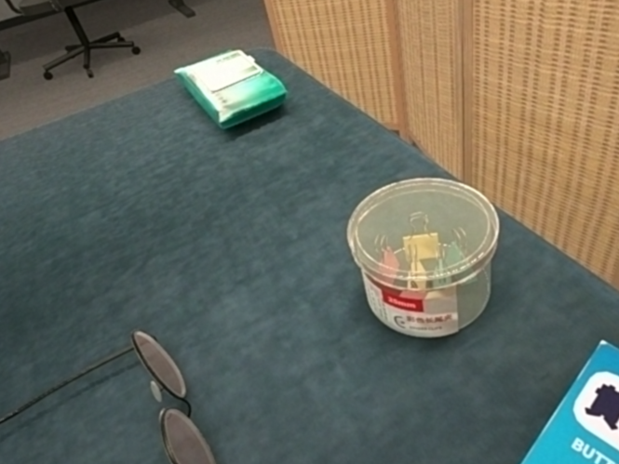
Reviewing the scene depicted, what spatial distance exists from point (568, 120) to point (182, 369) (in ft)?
3.073

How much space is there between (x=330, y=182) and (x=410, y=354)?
0.210m

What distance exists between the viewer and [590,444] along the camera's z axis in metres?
0.217

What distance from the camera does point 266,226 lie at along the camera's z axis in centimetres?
45.1

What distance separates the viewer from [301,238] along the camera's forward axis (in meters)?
0.428

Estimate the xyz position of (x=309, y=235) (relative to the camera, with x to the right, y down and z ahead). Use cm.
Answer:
(0.1, 0.2, 42.8)

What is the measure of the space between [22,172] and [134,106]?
175 millimetres

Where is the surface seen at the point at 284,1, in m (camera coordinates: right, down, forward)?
(-0.089, -0.829, 1.688)

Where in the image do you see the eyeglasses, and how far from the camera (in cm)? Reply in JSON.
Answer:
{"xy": [179, 427], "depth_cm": 28.2}

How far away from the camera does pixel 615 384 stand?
9.17 inches

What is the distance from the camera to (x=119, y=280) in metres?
0.441

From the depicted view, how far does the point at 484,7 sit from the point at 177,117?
0.733m

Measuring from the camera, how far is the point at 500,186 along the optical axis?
126.0 cm

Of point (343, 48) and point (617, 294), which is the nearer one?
point (617, 294)

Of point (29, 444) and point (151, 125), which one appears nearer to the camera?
point (29, 444)

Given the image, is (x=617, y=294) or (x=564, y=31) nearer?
(x=617, y=294)

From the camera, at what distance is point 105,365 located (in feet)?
1.225

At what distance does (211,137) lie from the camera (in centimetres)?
60.4
